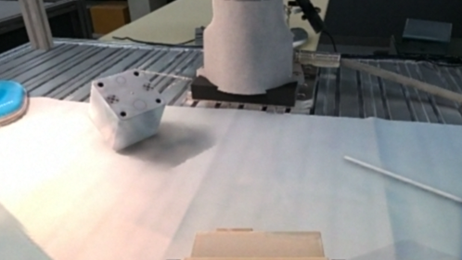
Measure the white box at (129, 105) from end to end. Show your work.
Physical size: about 10.2 cm
Opposite edges: (92, 122), (158, 92)
Size in pixels = sqrt((158 - 92)^2 + (122 - 92)^2) = 72 px
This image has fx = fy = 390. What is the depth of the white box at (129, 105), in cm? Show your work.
Distance from the camera = focal length * physical size / size in pixels = 390 * 10.2 / 72 = 55.2 cm
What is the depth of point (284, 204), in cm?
44.0
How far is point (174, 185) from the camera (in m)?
0.473
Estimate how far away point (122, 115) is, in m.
0.506
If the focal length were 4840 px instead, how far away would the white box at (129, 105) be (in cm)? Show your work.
Distance from the camera = focal length * physical size / size in pixels = 4840 * 10.2 / 72 = 685.7 cm
